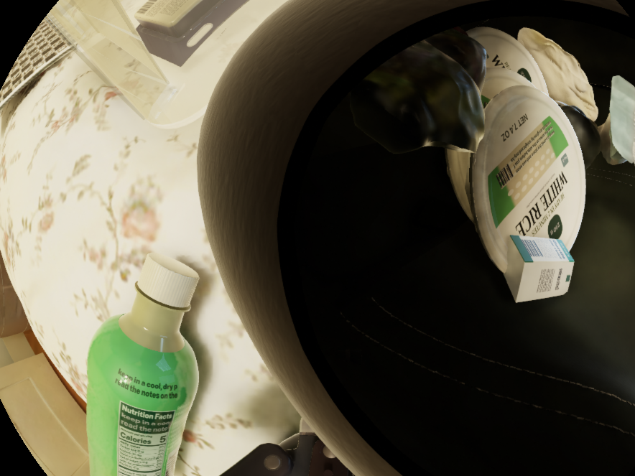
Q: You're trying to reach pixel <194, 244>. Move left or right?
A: Left
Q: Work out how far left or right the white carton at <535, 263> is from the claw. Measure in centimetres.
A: Right by 11.5 centimeters
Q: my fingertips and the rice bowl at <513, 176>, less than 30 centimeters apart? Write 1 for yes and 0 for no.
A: 1
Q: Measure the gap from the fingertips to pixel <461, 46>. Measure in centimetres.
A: 15.3 centimeters
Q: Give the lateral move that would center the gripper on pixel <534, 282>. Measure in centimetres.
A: Right by 11.8 centimeters
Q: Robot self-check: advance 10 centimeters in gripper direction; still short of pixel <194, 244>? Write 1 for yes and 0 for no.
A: 0
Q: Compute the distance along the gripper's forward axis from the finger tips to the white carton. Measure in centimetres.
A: 3.3 centimeters
